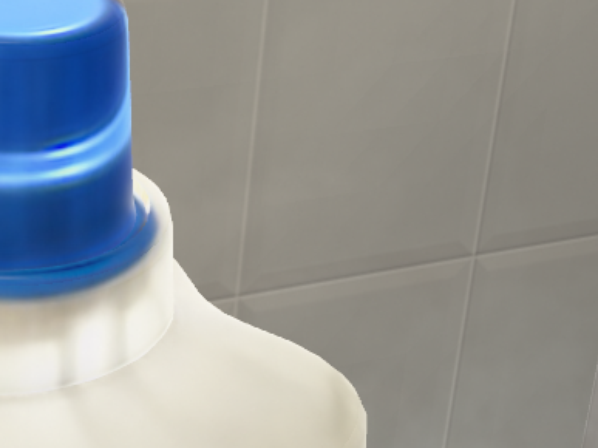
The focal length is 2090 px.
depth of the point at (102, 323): 32.5 centimetres
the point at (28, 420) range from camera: 31.8 centimetres
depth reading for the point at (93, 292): 32.1 centimetres
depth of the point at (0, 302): 31.4 centimetres
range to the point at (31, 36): 30.7 centimetres
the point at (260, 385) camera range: 34.3 centimetres
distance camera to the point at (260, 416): 33.7 centimetres
